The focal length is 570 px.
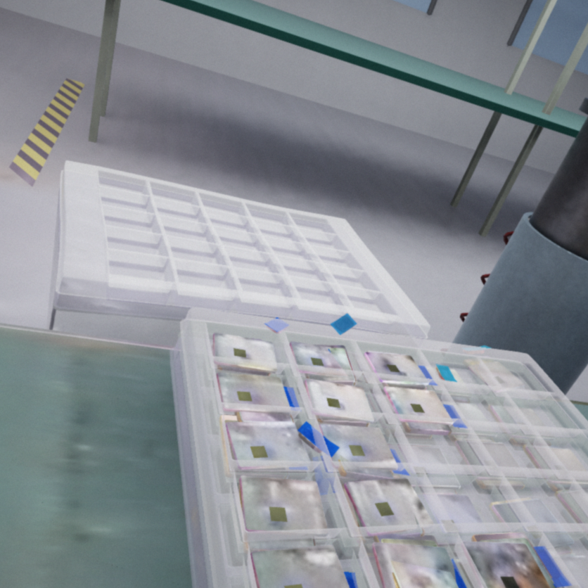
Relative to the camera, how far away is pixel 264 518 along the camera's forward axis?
0.238 m

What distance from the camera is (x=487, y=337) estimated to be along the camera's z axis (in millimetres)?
779

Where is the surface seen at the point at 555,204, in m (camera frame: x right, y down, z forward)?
(0.326, -0.112, 0.711)

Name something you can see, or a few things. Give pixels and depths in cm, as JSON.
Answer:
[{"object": "component tray", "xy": [497, 410], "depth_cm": 37.7}]

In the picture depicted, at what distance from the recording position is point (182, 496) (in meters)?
0.281

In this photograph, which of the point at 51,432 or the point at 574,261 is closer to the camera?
the point at 51,432

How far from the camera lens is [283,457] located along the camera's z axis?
0.271 metres

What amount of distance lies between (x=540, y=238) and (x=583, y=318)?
0.113 m

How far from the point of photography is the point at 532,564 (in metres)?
0.260

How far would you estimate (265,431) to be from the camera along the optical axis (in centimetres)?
28.3

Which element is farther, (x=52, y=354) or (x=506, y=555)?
(x=52, y=354)

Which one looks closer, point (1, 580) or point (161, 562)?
point (1, 580)

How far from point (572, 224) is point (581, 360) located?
0.619 feet

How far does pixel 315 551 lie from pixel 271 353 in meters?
0.134

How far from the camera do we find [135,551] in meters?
0.249

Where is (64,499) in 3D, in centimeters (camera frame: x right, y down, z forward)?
(-10.6, 9.4, 26.1)

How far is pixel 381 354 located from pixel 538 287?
0.424 meters

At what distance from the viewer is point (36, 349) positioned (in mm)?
340
